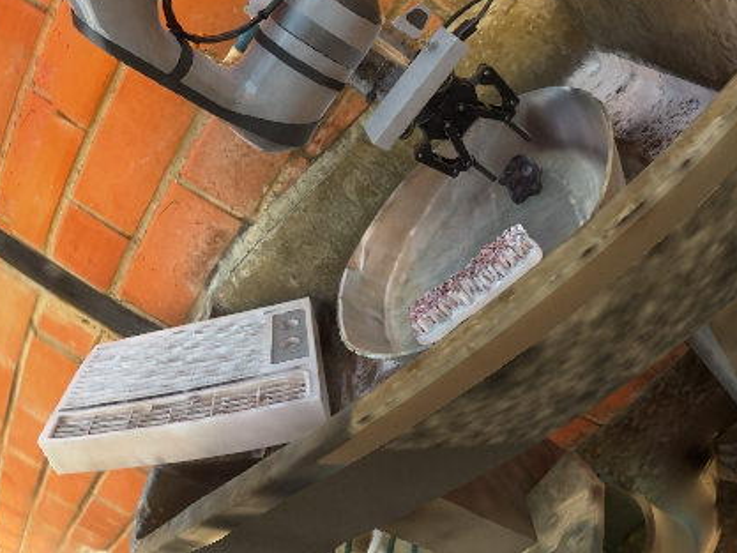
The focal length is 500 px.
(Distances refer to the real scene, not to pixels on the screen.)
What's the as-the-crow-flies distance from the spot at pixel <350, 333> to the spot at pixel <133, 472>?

Close to 45.8 in.

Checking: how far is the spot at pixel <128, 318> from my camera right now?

Close to 40.3 in.

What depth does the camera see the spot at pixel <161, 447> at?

It's about 23.9 in away.

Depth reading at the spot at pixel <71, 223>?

Roughly 35.2 in from the viewpoint.

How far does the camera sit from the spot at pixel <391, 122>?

Somewhere near 18.0 in.

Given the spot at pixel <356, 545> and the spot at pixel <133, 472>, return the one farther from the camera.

That's the spot at pixel <133, 472>.

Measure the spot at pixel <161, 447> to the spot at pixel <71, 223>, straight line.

Estimated: 21.6 in.

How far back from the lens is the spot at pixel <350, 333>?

Depth: 22.2 in.

